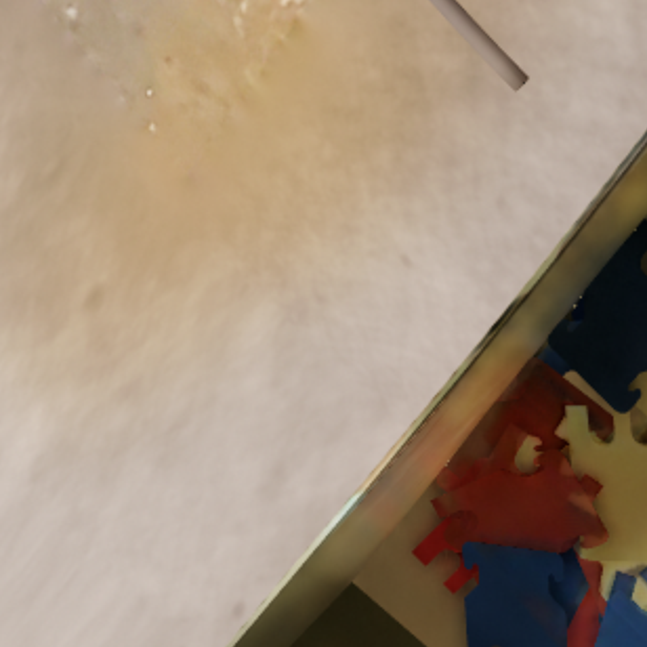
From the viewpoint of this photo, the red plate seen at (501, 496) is 69.1 cm away.
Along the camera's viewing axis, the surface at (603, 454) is 66.5 cm out.
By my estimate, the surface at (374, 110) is 74.2 cm from the camera.
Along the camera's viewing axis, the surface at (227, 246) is 81.2 cm out.
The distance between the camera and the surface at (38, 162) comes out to 85.0 cm.
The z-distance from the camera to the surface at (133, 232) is 83.8 cm.
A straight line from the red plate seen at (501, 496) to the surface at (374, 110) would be 21.6 cm long.
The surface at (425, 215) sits 75.0 cm from the camera.
